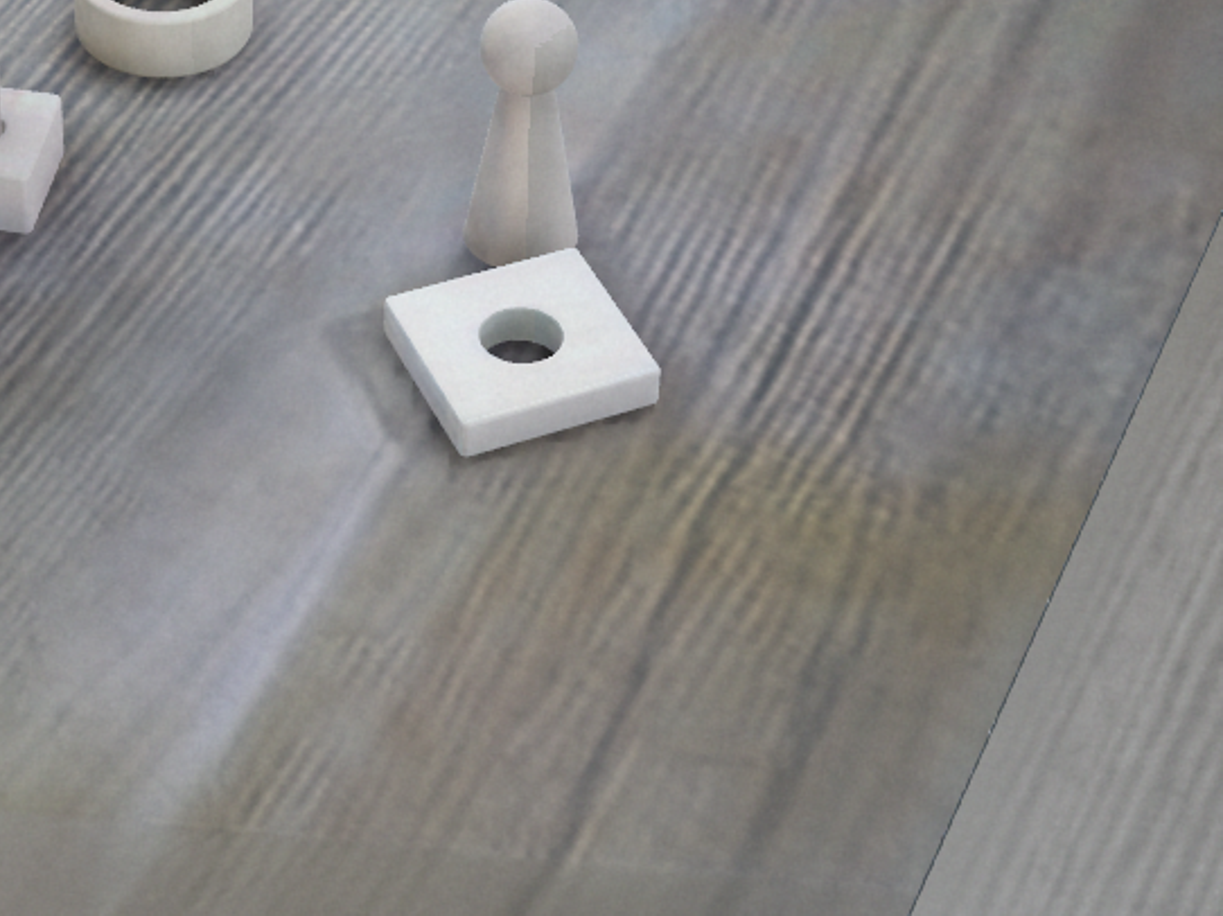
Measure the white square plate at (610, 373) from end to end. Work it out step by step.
True size ~ 4.6 cm
Edges: (413, 381), (627, 320)
Apparent size = sqrt((627 - 413)**2 + (381 - 320)**2) = 223 px
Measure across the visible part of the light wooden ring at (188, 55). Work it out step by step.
True size ~ 4.0 cm
Edges: (75, 10), (252, 10)
Apparent size = 252 - 75 = 177 px
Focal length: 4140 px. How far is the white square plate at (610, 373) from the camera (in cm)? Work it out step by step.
Distance from the camera = focal length * true size / apparent size = 4140 * 4.6 / 223 = 85.4 cm
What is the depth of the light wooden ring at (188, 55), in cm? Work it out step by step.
Distance from the camera = focal length * true size / apparent size = 4140 * 4.0 / 177 = 93.6 cm
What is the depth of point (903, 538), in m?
0.821
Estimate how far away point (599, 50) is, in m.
0.939
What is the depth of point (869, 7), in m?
0.952
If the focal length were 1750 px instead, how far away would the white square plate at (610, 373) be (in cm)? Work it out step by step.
Distance from the camera = focal length * true size / apparent size = 1750 * 4.6 / 223 = 36.1 cm
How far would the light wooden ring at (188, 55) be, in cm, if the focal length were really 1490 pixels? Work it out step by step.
Distance from the camera = focal length * true size / apparent size = 1490 * 4.0 / 177 = 33.7 cm
